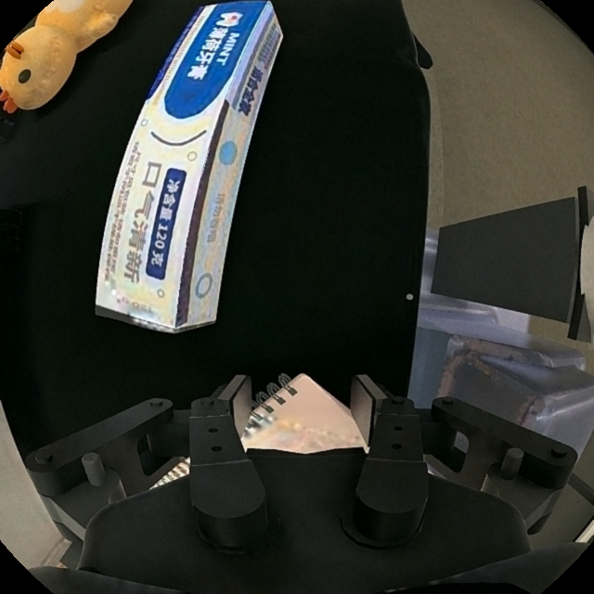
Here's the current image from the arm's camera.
Input: Estimate depth: point [94, 268]. Give it in centimeters. Leave out the unit.
Output: 15.9
Input: camera to point [393, 240] distance pls
Give it in centimeters. Leave out the unit.
Output: 16.1
Input: What distance is point [417, 89] from the camera at (centimeters)? Leave out the unit.
Output: 14.8
Input: How far apart are point [393, 240] and point [417, 89] in real space, point to point (centimeters)? Leave out the unit.
Output: 13.1
Input: Tell me the distance between point [243, 439] and point [117, 376]. Give it in centimeters. Leave out the unit.
Output: 12.1
